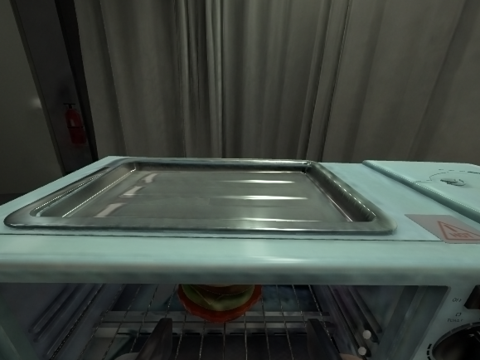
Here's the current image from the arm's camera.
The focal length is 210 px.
> Question for the scene: gripper goes 0.97 inches ahead in its facing direction — is the point at (123, 324) still beyond it?
Yes.
> Gripper needs to go left or right to reach the point at (123, 324)?
Left.
> how much do i slide the jaws over and up or down so they're lined up on the point at (232, 204)
0.2 inches to the left; 3.1 inches up.
> What's the approach-axis offset to the point at (232, 204) from the fingertips?
0.9 inches.
